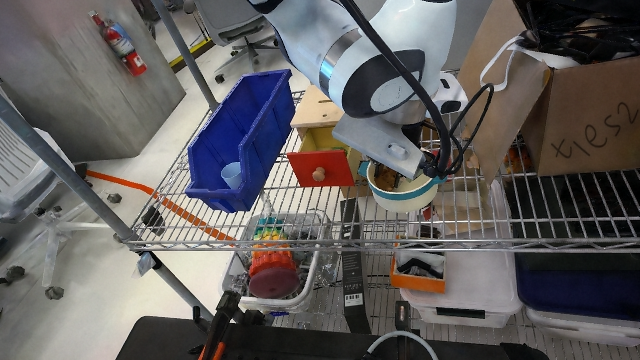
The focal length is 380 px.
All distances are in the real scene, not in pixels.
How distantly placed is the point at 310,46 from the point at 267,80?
1.715 feet

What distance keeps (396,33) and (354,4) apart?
0.069m

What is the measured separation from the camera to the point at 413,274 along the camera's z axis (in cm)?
99.1

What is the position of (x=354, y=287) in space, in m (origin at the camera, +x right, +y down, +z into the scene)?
(0.103, 0.321, 1.146)

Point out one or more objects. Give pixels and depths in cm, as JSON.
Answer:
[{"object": "orange tray", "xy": [436, 285], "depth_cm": 98.1}, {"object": "blue plastic bin", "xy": [263, 131], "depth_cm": 83.0}, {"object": "rainbow toy", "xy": [260, 283], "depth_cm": 111.7}, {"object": "navy tub lid", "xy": [571, 292], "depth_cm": 88.7}, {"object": "long black box", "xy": [353, 266], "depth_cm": 120.0}]

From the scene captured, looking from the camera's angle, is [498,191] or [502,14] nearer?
[502,14]

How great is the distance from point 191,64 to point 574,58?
921mm

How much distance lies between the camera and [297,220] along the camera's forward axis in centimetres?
140.2

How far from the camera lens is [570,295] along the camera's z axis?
884 mm

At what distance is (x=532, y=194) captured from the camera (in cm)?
106.7

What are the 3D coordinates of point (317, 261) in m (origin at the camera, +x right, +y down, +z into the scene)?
(-0.008, 0.263, 1.240)

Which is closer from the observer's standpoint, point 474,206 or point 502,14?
point 502,14

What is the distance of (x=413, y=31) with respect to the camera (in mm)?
421

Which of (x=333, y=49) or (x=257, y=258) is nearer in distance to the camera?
(x=333, y=49)

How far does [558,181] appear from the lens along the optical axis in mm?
1066

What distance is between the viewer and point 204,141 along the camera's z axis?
83.5cm

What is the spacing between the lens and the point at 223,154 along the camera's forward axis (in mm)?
888

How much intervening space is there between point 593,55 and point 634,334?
2.184ft
